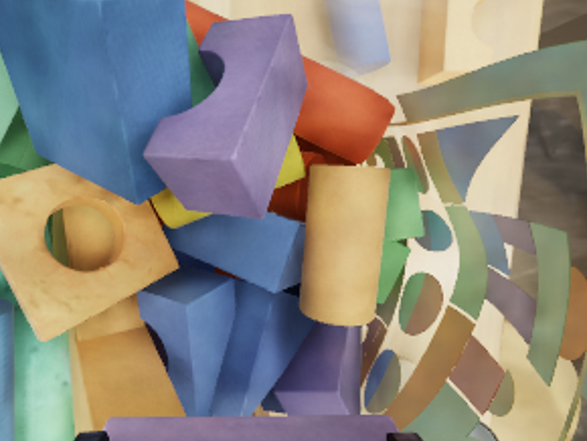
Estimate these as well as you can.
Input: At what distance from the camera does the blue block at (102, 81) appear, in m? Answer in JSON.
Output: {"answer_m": 0.117}
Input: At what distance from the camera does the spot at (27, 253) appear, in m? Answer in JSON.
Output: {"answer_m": 0.147}
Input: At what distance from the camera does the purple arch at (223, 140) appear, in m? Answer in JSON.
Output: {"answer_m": 0.125}
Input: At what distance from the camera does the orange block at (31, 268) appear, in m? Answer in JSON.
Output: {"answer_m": 0.147}
